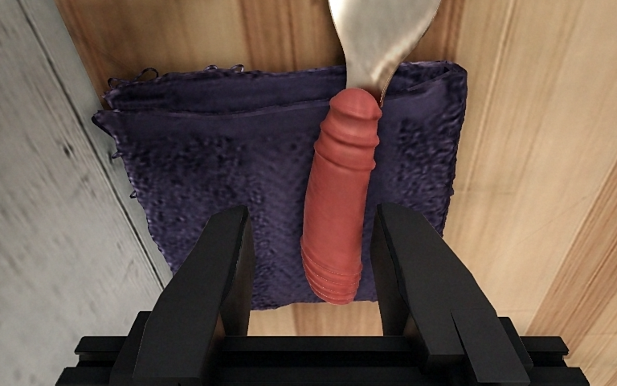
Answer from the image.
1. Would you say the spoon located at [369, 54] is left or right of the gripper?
right
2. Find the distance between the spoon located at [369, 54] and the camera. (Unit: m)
0.089 metres
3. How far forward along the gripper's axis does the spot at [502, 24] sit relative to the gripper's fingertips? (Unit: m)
0.026 metres
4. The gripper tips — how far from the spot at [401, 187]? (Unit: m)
0.032 metres
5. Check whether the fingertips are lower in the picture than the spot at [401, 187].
yes
